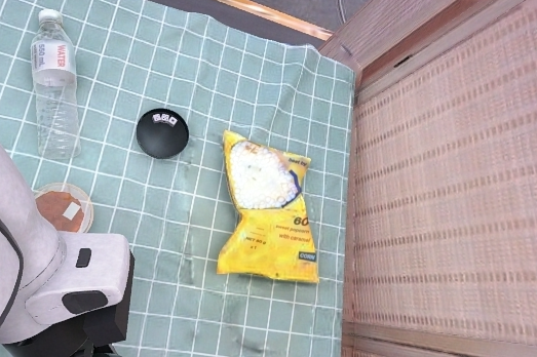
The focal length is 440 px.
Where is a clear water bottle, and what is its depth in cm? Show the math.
Pixel: (53, 116)
Edge pixels: (51, 18), (59, 158)
Apparent size = sqrt((59 - 51)^2 + (158 - 18)^2) = 140 px
Real size: about 21.0 cm
Depth = focal length * real size / apparent size = 440 * 21.0 / 140 = 66.0 cm
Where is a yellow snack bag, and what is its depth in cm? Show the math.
Pixel: (277, 175)
Edge pixels: (267, 276), (273, 148)
Apparent size = sqrt((273 - 267)^2 + (276 - 148)^2) = 128 px
Real size: about 21.5 cm
Depth = focal length * real size / apparent size = 440 * 21.5 / 128 = 73.9 cm
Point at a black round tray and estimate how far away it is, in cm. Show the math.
Pixel: (160, 143)
Edge pixels: (136, 133), (188, 133)
Apparent size = 188 - 136 = 52 px
Real size: about 8.3 cm
Depth = focal length * real size / apparent size = 440 * 8.3 / 52 = 70.2 cm
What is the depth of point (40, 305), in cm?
33.0
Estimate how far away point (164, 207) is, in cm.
68.9
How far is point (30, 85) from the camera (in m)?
0.665
